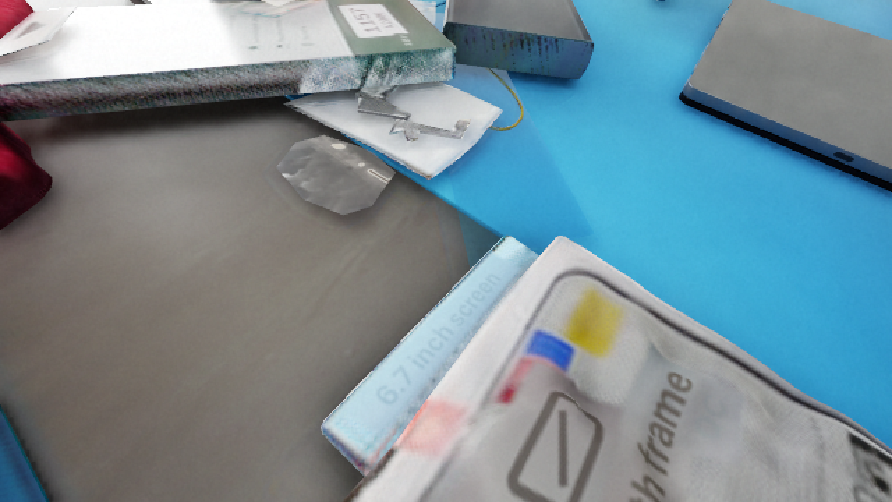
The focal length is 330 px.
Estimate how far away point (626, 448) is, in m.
0.061
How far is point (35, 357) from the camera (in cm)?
8.8
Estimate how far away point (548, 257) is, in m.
0.089
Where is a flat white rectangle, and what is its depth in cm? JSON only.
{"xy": [446, 102], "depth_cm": 16.1}
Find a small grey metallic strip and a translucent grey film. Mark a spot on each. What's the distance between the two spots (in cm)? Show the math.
Small grey metallic strip: pixel (409, 133), depth ≈ 14.1 cm
Translucent grey film: pixel (354, 188), depth ≈ 13.1 cm
Gap across the image ≈ 3.3 cm
Depth gap = 14.1 - 13.1 = 1.0 cm
Distance = √(gap across the image² + depth gap²) = √(3.3² + 1.0²) = 3.4 cm
